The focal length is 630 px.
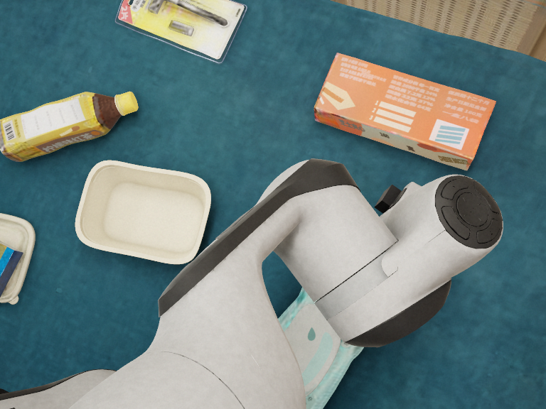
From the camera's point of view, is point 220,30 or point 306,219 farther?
point 220,30

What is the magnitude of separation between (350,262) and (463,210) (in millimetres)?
105

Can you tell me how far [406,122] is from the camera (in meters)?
0.857

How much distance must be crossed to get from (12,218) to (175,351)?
27.23 inches

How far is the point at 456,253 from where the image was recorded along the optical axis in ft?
1.727

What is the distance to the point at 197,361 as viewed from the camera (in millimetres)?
346

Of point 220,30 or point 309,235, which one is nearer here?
point 309,235

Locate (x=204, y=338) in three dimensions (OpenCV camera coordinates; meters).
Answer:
(-0.040, 0.078, 0.366)

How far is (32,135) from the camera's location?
3.004 feet

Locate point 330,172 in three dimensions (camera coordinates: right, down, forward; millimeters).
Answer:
(51, -28, 555)

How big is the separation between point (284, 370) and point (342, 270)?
0.173 meters

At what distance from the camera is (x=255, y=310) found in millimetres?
399

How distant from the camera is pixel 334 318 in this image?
552 millimetres

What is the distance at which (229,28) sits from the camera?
0.970 meters

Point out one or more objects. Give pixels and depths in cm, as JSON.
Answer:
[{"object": "yellow drink bottle", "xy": [19, 133], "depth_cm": 91.8}, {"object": "orange food box", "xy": [446, 126], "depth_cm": 84.8}, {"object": "cream food container", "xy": [175, 228], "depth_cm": 91.9}]

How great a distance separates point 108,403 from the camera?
0.312 meters

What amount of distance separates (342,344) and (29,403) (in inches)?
16.56

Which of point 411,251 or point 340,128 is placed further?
point 340,128
